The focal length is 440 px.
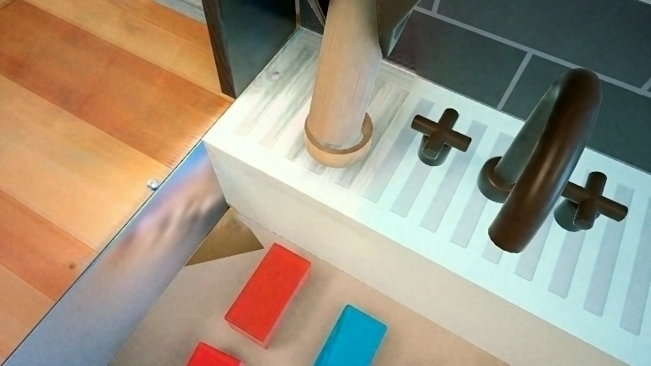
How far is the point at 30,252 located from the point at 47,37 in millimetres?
165

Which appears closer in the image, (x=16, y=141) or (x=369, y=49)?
(x=369, y=49)

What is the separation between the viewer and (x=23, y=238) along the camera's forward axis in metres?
0.236

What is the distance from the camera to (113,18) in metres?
0.322

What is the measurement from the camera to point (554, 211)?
0.248 m

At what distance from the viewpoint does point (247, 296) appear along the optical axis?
285 mm

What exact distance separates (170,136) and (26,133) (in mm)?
88

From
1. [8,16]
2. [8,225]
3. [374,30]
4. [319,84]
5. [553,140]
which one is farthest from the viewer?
[8,16]

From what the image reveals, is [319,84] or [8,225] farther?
[8,225]

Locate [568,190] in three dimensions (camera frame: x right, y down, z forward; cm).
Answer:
(12.6, 0.4, 22.8)

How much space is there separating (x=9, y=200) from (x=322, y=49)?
19.5cm

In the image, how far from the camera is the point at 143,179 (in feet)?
0.839

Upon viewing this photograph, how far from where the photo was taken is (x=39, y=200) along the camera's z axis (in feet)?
0.812

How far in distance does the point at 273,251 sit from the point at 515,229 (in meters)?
0.187

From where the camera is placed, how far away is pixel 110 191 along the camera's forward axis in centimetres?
25.1

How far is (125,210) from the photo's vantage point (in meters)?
0.245

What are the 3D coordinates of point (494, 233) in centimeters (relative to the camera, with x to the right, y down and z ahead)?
(5.9, 1.8, 15.3)
